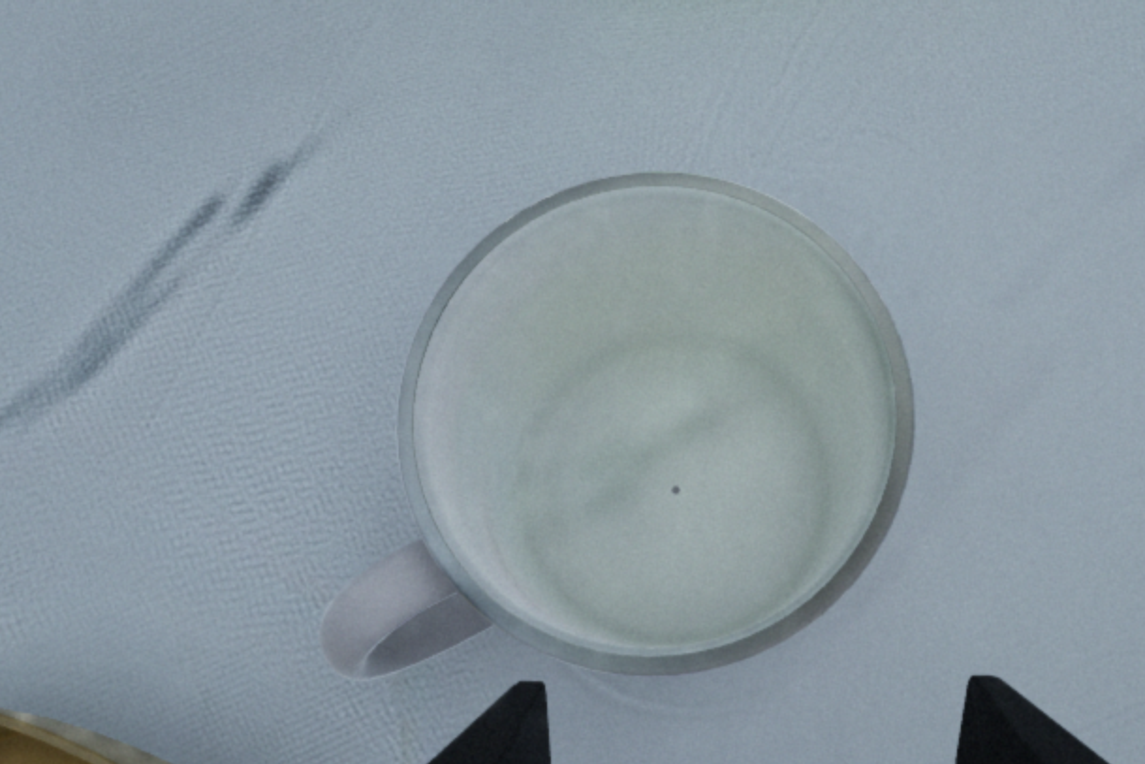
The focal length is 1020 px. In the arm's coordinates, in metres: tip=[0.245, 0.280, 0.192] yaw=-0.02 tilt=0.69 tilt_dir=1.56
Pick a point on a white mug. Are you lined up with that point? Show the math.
White mug: at (722, 399)
Spot straight below the gripper: (737, 693)
Offset right in the picture ≈ -0.004 m
Offset up in the picture ≈ 0.070 m
Picture right, in the arm's axes = (cos(yaw), sin(yaw)) = (cos(-0.02), sin(-0.02)) = (1.000, -0.020)
Picture up, in the arm's axes = (-sin(yaw), cos(yaw)) = (0.020, 1.000)
Move = offset right × picture right + offset up × picture up = -0.004 × (1.000, -0.020) + 0.070 × (0.020, 1.000) = (-0.003, 0.070) m
New position = tip + move = (0.245, 0.280) + (-0.003, 0.070) = (0.242, 0.350) m
Distance to move = √((-0.003)² + 0.070²) = 0.070 m
Lined up (within 0.02 m)? 0.070 ≥ 0.02, so no
